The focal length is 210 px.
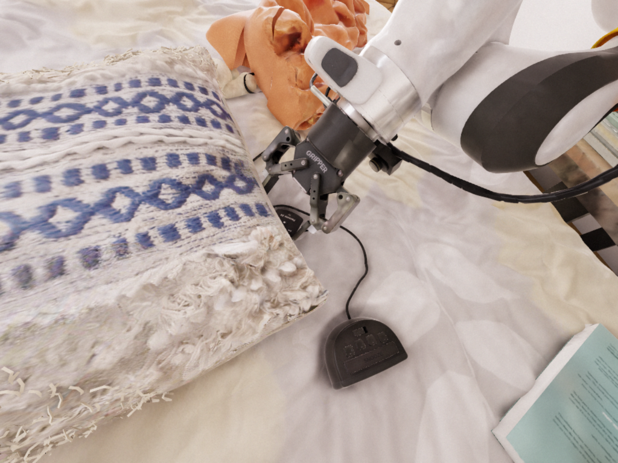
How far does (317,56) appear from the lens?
0.614 ft

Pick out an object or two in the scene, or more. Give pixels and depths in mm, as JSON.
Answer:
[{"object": "black electronic gadget", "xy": [372, 345], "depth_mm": 259}]

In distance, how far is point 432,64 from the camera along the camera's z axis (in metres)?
0.194

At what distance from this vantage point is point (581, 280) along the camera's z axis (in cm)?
38.1

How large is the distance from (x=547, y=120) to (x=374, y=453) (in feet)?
1.185

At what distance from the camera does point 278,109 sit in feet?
1.453

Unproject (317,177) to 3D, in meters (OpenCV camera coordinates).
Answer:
(0.011, -0.067, 0.267)

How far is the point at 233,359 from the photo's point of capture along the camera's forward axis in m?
0.255

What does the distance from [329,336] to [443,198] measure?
1.191ft

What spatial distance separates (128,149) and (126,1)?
645 mm

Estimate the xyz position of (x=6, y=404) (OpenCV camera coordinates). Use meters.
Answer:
(-0.213, 0.122, 0.151)

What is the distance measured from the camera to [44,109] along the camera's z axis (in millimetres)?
244

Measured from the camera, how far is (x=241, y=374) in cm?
24.7

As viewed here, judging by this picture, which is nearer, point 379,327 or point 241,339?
point 241,339

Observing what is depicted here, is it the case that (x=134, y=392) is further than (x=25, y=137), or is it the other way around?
(x=25, y=137)

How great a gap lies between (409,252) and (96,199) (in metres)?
0.402

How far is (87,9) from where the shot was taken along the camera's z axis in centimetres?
49.6

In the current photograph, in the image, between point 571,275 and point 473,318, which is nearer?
point 473,318
